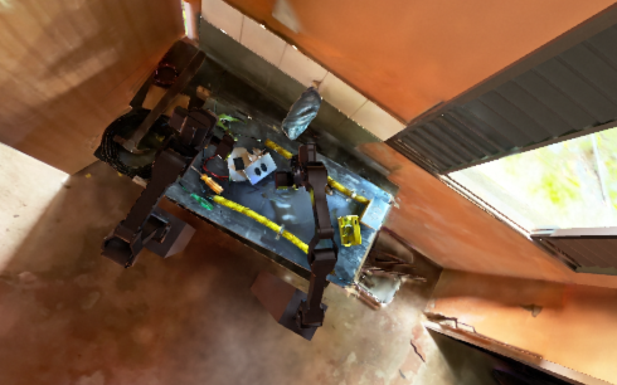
### What distance is pixel (90, 141) from the camera at in m? Just the number.
1.74

### What's farther from the viewpoint: pixel (98, 108) or the white cover plate at (241, 178)?
pixel (98, 108)

### Taking depth into account, what's the distance between the hammer at (198, 61) and the yellow conduit at (271, 224) in m? Just the number.
0.68

### Quick check: how far is the white cover plate at (241, 178) from pixel (134, 150) in m? Just the number.
0.40

### what is distance of the hammer at (198, 61) to the camera
Report lengths in m. Just the number.
1.35

### For the log: distance between pixel (90, 141) and pixel (550, 223) in m? Just the number.
2.13

